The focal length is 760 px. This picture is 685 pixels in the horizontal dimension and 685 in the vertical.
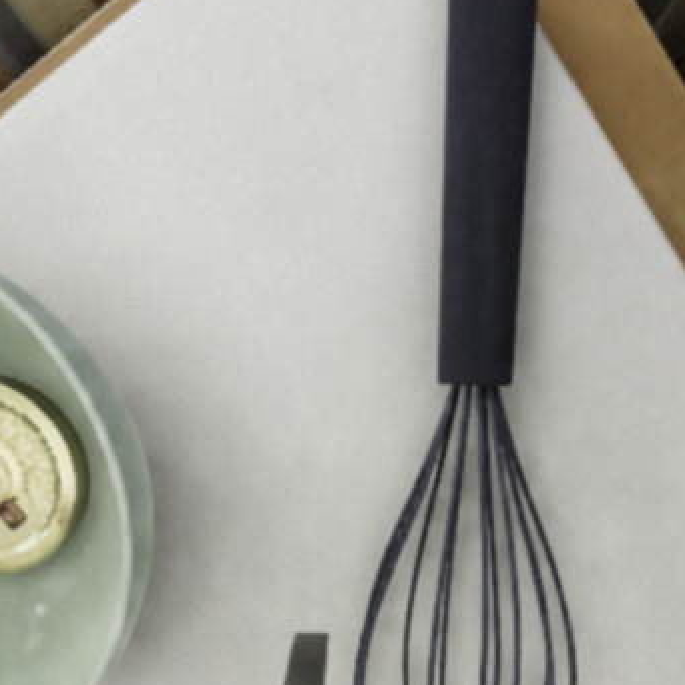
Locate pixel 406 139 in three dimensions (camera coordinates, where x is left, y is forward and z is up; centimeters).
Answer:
(-1.9, 24.1, 5.7)

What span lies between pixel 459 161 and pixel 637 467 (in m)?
0.11

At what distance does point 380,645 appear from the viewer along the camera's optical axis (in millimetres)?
242

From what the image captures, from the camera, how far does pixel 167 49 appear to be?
0.816 ft

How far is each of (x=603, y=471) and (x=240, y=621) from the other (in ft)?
0.43

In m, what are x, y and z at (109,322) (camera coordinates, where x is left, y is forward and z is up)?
(0.076, 0.252, 0.004)

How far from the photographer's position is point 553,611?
0.775ft

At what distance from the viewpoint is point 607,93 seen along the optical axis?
27.4 cm

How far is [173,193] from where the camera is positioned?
0.817ft

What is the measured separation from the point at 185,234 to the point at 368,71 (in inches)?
2.85

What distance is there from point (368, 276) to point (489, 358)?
0.168 feet

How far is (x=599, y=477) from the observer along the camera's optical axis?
0.23 metres

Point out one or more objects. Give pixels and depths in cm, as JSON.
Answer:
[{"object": "gold lid", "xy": [13, 448], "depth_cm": 24.1}, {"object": "black whisk", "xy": [499, 133], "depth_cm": 21.2}]

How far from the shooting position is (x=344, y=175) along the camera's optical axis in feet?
0.80

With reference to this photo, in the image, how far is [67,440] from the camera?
0.24 metres
